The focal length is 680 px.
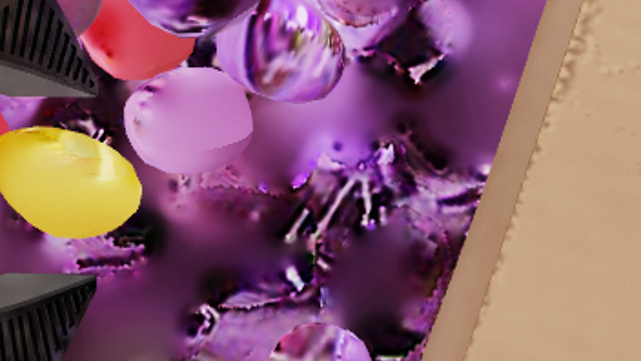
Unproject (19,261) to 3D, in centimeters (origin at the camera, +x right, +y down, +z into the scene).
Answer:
(-10.2, 2.7, 22.8)

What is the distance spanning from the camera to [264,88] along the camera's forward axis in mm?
211

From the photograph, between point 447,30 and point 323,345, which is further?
point 447,30

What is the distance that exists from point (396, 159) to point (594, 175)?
3.26 inches

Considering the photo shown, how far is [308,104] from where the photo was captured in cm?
23.2

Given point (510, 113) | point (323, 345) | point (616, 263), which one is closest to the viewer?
point (616, 263)

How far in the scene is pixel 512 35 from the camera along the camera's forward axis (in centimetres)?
23.5

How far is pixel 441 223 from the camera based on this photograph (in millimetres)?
224

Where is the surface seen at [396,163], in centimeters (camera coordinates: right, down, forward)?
(2.5, -0.6, 22.5)

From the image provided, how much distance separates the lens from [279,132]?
232 millimetres

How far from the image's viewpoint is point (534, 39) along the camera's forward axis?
23.2cm

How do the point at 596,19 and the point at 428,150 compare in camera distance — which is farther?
the point at 428,150

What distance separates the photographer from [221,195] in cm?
23.2

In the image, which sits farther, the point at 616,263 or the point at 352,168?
the point at 352,168

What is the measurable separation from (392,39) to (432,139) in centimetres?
3.8

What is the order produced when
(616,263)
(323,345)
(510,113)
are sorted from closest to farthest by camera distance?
1. (616,263)
2. (323,345)
3. (510,113)

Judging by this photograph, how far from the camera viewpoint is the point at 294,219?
231mm

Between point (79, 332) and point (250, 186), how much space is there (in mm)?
75

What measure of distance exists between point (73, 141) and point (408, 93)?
0.11m

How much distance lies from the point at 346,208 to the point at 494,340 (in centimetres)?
9.2

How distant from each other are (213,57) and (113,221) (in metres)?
0.07

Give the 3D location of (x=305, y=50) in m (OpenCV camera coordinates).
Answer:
(-0.005, -0.039, 0.206)

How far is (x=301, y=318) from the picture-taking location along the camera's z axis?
22.7cm
